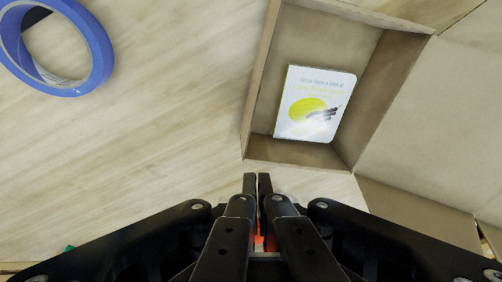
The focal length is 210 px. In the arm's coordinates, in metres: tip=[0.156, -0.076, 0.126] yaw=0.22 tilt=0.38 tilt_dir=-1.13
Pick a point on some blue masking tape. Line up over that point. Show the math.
Blue masking tape: pixel (11, 50)
Where the gripper would land: (242, 98)
Gap right in the picture: about -0.234 m
Gap up in the picture: about 0.067 m
Picture right, in the arm's axes = (cos(yaw), sin(yaw)) = (cos(0.22), sin(0.22)) = (0.976, 0.218)
Picture up, in the arm's axes = (-sin(yaw), cos(yaw)) = (-0.218, 0.976)
Move = gap right * picture right + gap up * picture up = -0.234 * (0.976, 0.218) + 0.067 * (-0.218, 0.976) = (-0.243, 0.014) m
Goal = tip + move = (0.156, -0.076) + (-0.243, 0.014) = (-0.087, -0.062) m
Distance to move = sqrt((-0.243)^2 + 0.014^2) = 0.243 m
Lined up before the move (within 0.02 m)? 0.243 >= 0.02, so no
